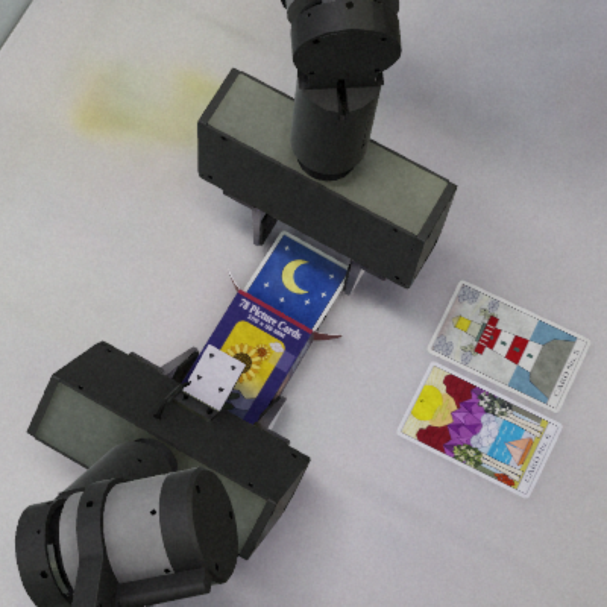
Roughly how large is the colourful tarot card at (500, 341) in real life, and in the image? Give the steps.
Real size ≈ 10.1 cm
Edge pixels: (443, 314), (575, 377)
Size in pixels = √((575 - 443)² + (377 - 314)²) = 146 px
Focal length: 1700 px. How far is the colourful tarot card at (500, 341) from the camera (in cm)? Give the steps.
Depth = focal length · real size / size in pixels = 1700 · 10.1 / 146 = 117.6 cm
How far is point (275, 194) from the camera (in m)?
1.064
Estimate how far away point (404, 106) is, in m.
1.242
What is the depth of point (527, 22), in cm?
125.7
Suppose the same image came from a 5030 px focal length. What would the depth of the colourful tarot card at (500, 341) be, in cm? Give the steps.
Depth = focal length · real size / size in pixels = 5030 · 10.1 / 146 = 348.0 cm
